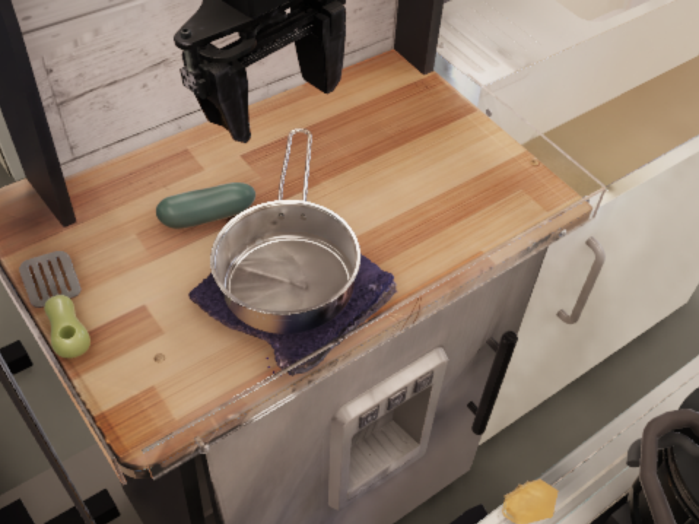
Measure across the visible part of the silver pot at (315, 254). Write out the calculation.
Real size ≈ 9.2 cm
Opposite edges: (211, 269), (337, 214)
Apparent size = sqrt((337 - 211)^2 + (269 - 214)^2) = 137 px
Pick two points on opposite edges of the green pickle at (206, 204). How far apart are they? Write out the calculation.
Real size ≈ 7.1 cm
Opposite edges: (157, 217), (255, 192)
Apparent size = sqrt((255 - 157)^2 + (217 - 192)^2) = 101 px
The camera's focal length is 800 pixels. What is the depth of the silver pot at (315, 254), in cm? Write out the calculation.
Distance = focal length * real size / apparent size = 800 * 9.2 / 137 = 53.7 cm
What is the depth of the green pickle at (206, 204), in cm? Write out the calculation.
Distance = focal length * real size / apparent size = 800 * 7.1 / 101 = 56.2 cm
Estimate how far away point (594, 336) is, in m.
1.027
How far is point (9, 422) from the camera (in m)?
1.044
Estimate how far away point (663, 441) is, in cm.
38.8
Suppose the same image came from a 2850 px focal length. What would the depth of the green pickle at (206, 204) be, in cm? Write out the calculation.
Distance = focal length * real size / apparent size = 2850 * 7.1 / 101 = 200.3 cm
